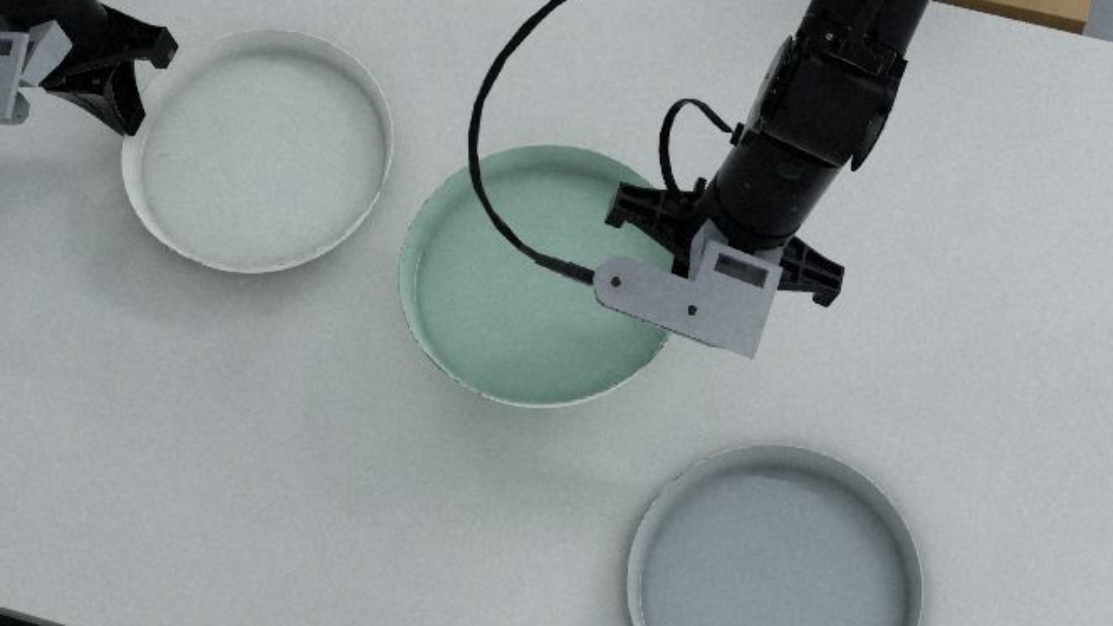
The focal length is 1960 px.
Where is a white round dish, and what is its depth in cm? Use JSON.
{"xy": [234, 150], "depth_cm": 134.4}
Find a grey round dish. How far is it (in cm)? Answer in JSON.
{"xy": [836, 586], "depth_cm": 123.4}
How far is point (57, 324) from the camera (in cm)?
131.5
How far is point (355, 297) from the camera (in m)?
1.322
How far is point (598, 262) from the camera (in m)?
1.259
